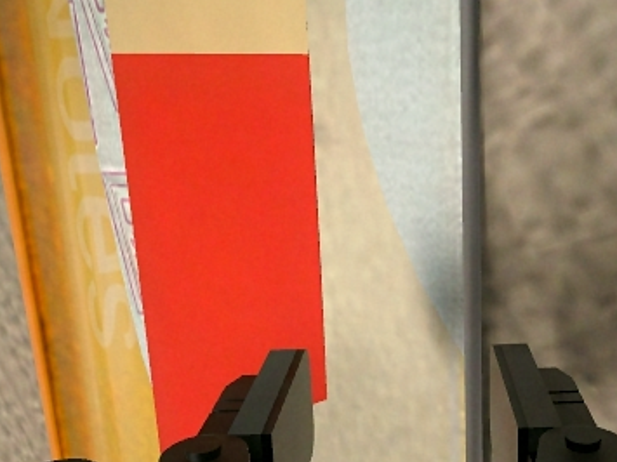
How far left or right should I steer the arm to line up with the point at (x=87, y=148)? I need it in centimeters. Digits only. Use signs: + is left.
8.9
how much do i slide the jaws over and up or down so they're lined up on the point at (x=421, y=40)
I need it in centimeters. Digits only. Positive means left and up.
-0.4, 6.6
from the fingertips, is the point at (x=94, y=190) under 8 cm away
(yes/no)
no
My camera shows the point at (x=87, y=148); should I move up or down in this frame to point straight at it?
up
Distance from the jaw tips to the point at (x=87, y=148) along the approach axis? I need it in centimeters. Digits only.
8.8
